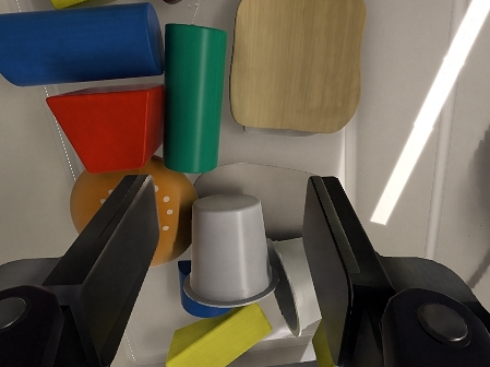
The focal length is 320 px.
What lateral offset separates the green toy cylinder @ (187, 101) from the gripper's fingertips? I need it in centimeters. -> 2.3 centimeters left.
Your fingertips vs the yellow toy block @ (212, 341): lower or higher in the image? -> Higher.
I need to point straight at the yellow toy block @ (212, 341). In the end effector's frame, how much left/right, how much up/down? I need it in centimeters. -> 1.9 centimeters left, 13.9 centimeters down.
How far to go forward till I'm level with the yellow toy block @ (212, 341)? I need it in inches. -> 2.3 inches.
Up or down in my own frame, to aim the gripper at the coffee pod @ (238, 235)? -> Down.
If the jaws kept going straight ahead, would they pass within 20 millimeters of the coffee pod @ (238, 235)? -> Nope.
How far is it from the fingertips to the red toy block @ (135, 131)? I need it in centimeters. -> 6.4 centimeters.
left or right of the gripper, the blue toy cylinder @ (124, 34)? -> Left.
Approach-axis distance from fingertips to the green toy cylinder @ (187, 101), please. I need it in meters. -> 0.065 meters.
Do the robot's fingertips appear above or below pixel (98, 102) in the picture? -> Below.
